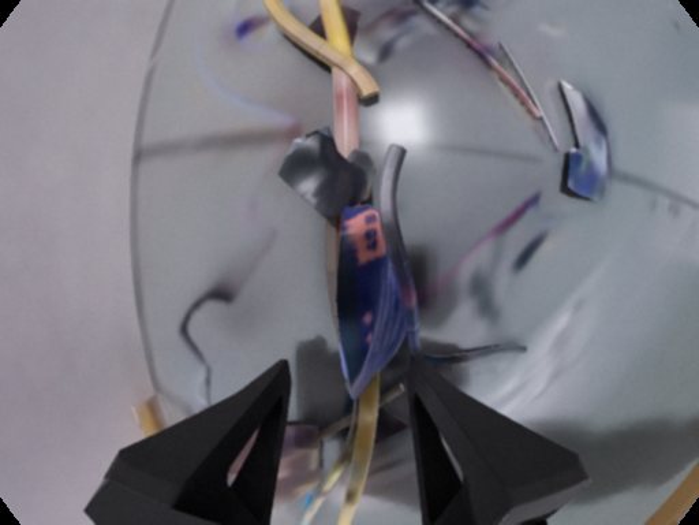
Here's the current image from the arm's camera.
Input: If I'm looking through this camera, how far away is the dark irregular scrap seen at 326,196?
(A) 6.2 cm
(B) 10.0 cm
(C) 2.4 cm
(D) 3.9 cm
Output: (B)
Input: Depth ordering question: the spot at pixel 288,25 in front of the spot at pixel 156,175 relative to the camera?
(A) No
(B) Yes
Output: (B)
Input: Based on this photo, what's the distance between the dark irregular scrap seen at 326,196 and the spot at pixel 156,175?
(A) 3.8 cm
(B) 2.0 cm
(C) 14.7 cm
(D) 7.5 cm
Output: (C)
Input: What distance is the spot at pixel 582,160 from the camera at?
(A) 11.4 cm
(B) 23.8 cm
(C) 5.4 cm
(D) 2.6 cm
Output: (A)
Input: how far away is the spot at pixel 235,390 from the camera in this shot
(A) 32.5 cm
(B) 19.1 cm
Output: (B)
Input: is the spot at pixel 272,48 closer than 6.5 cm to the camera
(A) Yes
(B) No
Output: (B)
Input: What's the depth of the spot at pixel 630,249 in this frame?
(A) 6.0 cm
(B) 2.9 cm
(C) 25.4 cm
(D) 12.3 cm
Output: (D)
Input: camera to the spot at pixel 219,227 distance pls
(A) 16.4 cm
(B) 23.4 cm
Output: (A)
